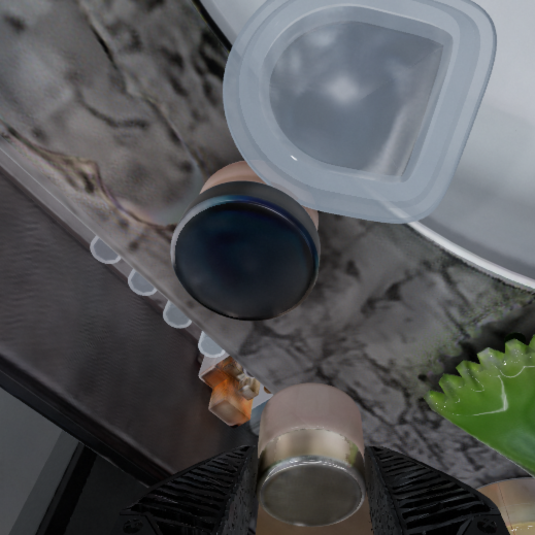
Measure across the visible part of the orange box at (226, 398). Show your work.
Real size ≈ 6.0 cm
Opposite edges: (215, 386), (248, 420)
Size in pixels = √((248 − 215)² + (420 − 386)²) = 47 px
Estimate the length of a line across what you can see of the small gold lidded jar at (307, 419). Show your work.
Real size ≈ 3.4 cm
Opposite edges: (261, 419), (361, 420)
Size in pixels = √((361 − 261)² + (420 − 419)²) = 100 px
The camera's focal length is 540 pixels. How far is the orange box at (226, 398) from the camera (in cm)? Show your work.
Distance = focal length × real size / size in pixels = 540 × 6.0 / 47 = 68.9 cm
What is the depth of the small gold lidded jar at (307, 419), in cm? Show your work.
Distance = focal length × real size / size in pixels = 540 × 3.4 / 100 = 18.4 cm
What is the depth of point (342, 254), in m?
0.206
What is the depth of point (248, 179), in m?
0.168
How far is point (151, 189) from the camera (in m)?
0.193
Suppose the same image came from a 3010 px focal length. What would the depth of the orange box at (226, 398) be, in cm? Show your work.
Distance = focal length × real size / size in pixels = 3010 × 6.0 / 47 = 384.3 cm
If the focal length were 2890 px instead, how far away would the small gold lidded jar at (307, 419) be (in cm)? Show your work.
Distance = focal length × real size / size in pixels = 2890 × 3.4 / 100 = 98.3 cm
